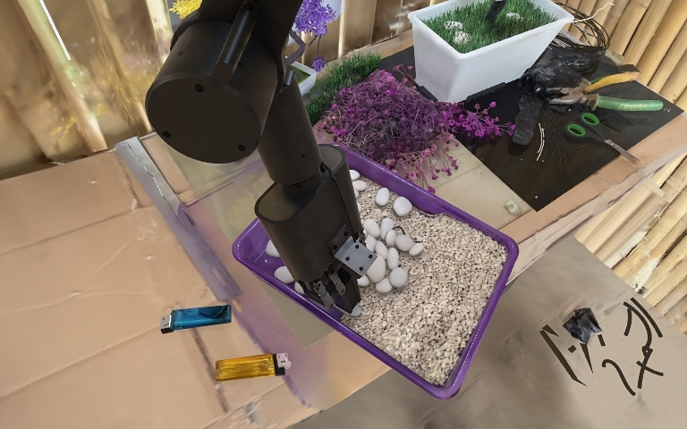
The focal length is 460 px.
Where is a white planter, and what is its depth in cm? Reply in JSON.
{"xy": [472, 71], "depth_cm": 73.5}
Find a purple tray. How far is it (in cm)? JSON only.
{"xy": [255, 247], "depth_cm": 59.5}
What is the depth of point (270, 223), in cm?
37.4
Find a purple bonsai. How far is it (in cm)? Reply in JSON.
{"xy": [305, 75], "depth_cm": 77.2}
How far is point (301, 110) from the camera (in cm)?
33.2
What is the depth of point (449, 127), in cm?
76.1
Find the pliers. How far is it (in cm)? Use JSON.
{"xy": [626, 105], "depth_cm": 79.2}
